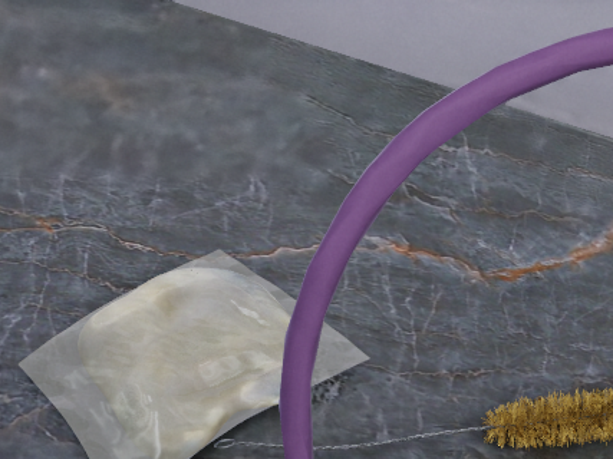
Q1. As seen in the photo, which lies farther from the camera: point <415, 367> or point <536, 58>? Answer in a sentence.
A1. Point <415, 367>, it's more distant.

Q2. What is the direct line distance between point <415, 367> and point <310, 207>? Tell me briefly.
A2. roughly 0.102 m

Q3. How far into the scene is point <310, 207>, counting from the camera? Tell me briefly.
A3. Somewhere near 0.971 m.

Q4. please estimate depth for point <272, 234>
Tell me briefly.
A4. 0.956 m from the camera.

Q5. How far from the camera would you say point <487, 420> is? Tell me briefly.
A5. Roughly 0.898 m from the viewpoint.

Q6. Report the depth value at point <389, 369>. Answer in a sentence.
A6. It's 0.911 m away.

